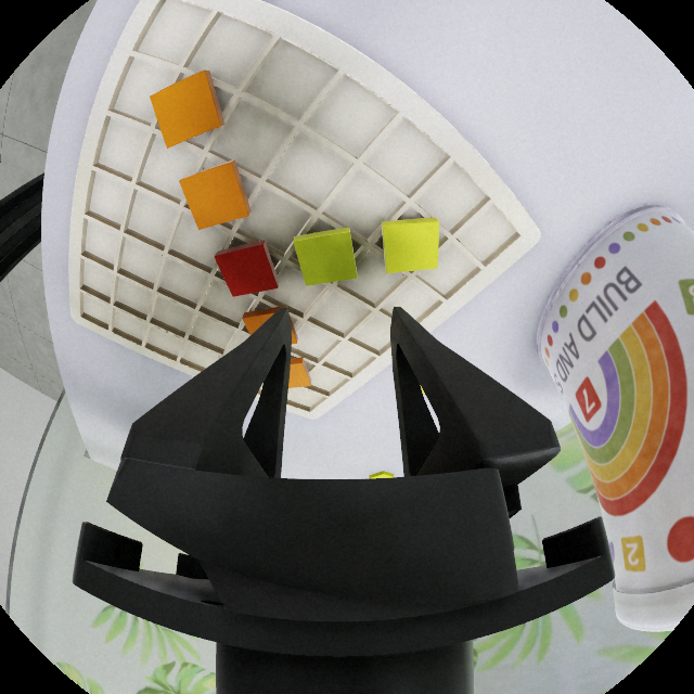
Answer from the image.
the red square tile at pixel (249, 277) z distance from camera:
14 cm.
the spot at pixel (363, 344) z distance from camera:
19 cm.
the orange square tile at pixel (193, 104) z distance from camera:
8 cm.
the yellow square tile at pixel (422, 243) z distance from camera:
13 cm.
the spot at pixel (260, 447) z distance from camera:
9 cm.
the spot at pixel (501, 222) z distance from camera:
13 cm.
